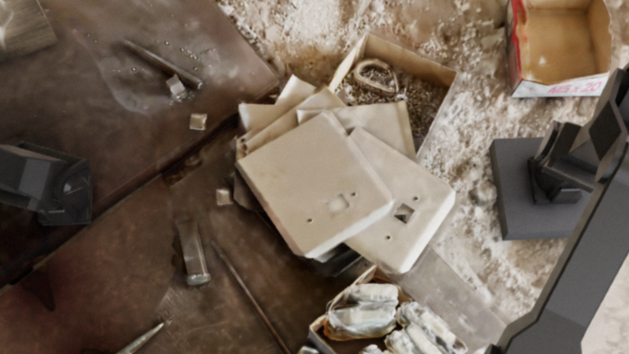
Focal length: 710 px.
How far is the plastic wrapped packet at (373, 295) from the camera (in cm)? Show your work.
Real size ≈ 5.9 cm
Endpoints: (348, 294), (397, 296)
Apparent size = √((397 − 348)² + (296 − 294)²) = 49 px
Depth = focal length × real size / apparent size = 710 × 5.9 / 49 = 85.5 cm
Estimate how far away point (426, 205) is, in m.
0.903
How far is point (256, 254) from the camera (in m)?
0.911
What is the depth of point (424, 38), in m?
1.070
